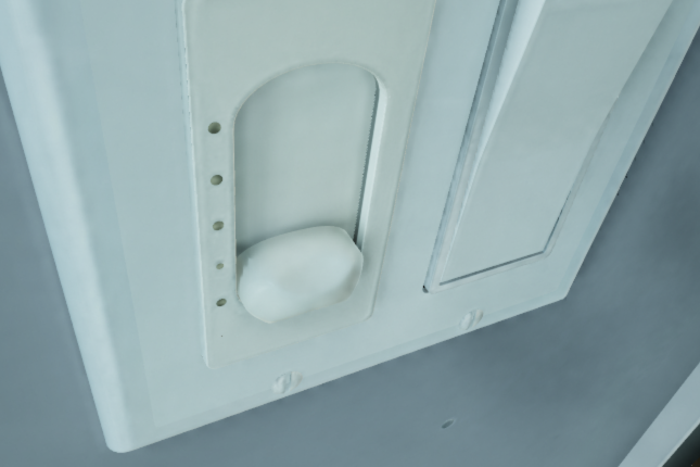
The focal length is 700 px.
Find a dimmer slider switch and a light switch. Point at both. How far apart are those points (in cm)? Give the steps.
Dimmer slider switch: at (323, 263), depth ≈ 11.3 cm
Light switch: at (532, 167), depth ≈ 12.9 cm
Difference across the image ≈ 4.1 cm
Depth difference = 12.9 - 11.3 = 1.6 cm
Distance = √(difference across the image² + depth difference²) = √(4.1² + 1.6²) = 4.4 cm
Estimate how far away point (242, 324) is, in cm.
11.9
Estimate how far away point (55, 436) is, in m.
0.126
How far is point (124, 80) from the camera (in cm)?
8.0
